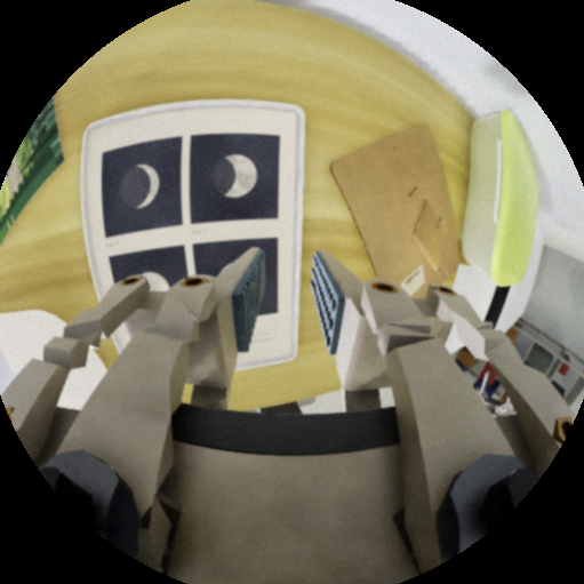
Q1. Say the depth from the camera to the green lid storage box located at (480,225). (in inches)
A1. The depth is 8.0 inches.

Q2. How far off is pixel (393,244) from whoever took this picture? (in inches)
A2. It's about 7.9 inches away.

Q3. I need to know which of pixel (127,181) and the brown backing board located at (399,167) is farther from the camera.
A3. The brown backing board located at (399,167) is further away.

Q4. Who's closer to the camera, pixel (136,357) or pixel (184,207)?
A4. Pixel (136,357) is the nearer one.

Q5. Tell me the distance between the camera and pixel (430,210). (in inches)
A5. Pixel (430,210) sits about 7.7 inches away.

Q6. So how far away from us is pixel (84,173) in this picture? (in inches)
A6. Approximately 3.2 inches.

